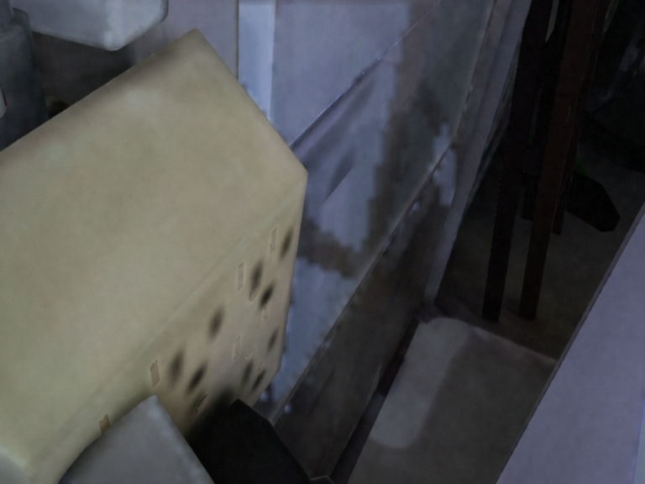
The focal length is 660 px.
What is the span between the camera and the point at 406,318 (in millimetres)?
1308

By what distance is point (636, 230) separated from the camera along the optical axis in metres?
0.429

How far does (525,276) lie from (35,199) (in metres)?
1.359

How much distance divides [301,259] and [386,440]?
794mm

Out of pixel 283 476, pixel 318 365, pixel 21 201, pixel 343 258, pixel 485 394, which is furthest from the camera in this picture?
pixel 485 394

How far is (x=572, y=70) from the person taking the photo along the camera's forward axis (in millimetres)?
1075

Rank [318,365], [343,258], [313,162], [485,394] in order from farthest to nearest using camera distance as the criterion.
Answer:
[485,394], [318,365], [343,258], [313,162]

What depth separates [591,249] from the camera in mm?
1655

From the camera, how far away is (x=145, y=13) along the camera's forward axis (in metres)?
0.119

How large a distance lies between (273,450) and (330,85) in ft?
1.000

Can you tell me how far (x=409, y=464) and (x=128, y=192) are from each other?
1162mm

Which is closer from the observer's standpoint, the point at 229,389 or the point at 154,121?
the point at 154,121

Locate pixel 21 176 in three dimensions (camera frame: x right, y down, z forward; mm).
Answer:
(-48, -11, 106)

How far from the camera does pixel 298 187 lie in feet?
0.470

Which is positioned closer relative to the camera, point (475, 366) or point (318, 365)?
point (318, 365)

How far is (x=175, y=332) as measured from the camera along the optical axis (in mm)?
119

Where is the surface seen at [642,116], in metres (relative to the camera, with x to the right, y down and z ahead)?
(0.908, -0.356, 1.872)

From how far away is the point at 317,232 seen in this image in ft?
1.745

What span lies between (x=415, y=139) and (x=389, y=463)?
0.672 m

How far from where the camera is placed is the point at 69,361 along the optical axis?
10.2 centimetres

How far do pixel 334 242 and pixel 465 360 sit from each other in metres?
0.860

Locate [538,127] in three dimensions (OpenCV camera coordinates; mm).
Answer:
(506, -268, 1544)

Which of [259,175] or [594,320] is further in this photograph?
[594,320]
